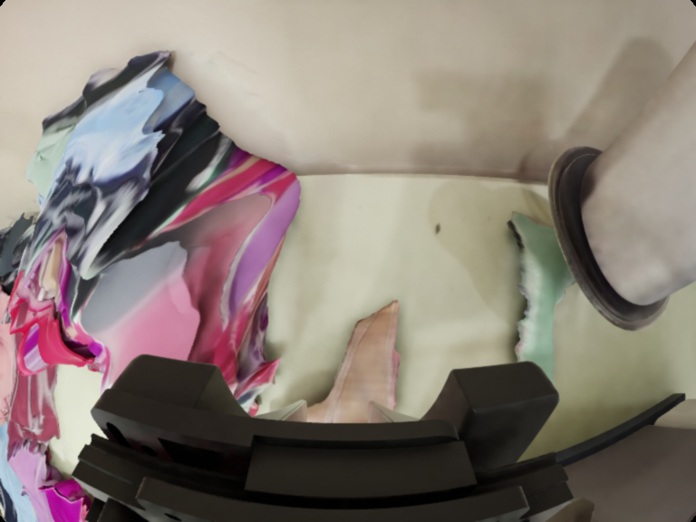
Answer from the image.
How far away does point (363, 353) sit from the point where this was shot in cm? approximately 18.8 centimetres
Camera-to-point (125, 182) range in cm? approximately 11.7 centimetres
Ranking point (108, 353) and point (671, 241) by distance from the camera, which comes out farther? point (108, 353)
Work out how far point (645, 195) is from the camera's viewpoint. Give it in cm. approximately 8.6 centimetres
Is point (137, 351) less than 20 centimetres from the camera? yes
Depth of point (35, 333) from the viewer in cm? approximately 11.6 centimetres
